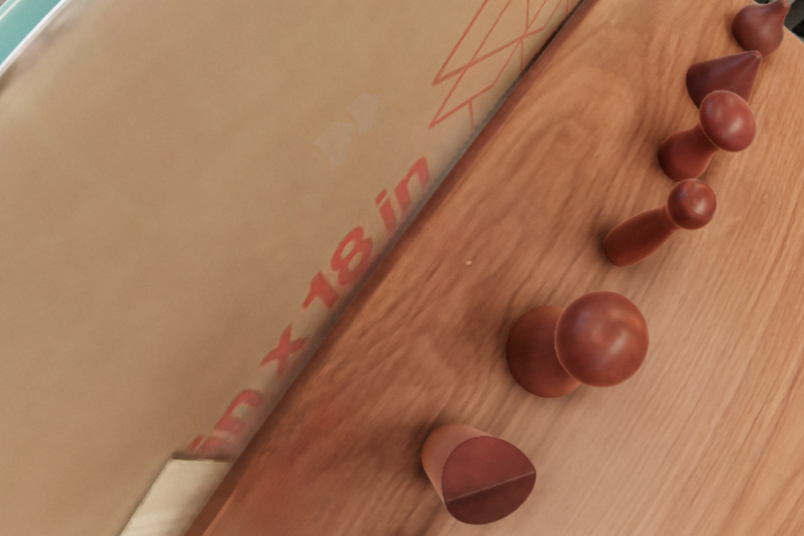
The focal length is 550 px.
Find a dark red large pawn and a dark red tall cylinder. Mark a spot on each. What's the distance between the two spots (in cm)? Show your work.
Dark red large pawn: pixel (608, 332), depth ≈ 15.1 cm
Dark red tall cylinder: pixel (475, 486), depth ≈ 14.4 cm
Difference in the image plane ≈ 5.9 cm
Depth difference = 15.1 − 14.4 = 0.7 cm
Distance = √(difference in the image plane² + depth difference²) = √(5.9² + 0.7²) = 5.9 cm
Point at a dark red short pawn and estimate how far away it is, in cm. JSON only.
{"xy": [734, 127], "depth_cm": 17.7}
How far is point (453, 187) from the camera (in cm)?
23.2
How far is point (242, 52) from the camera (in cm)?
11.2
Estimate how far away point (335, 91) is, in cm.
15.0
